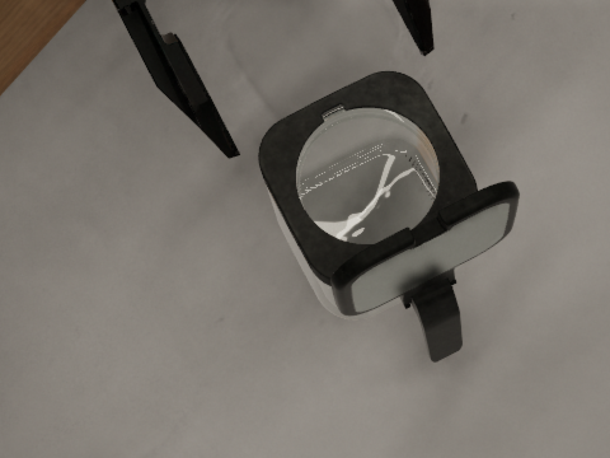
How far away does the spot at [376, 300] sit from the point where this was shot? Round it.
approx. 24 inches
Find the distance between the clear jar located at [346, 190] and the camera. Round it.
approx. 28 inches
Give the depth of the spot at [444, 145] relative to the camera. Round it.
approx. 26 inches
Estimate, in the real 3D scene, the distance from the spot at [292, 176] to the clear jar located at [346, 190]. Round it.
approx. 3 inches
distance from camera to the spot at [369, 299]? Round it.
approx. 24 inches
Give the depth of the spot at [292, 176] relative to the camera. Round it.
approx. 26 inches
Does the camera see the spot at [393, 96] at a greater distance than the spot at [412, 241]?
yep
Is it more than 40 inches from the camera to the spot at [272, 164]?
nope
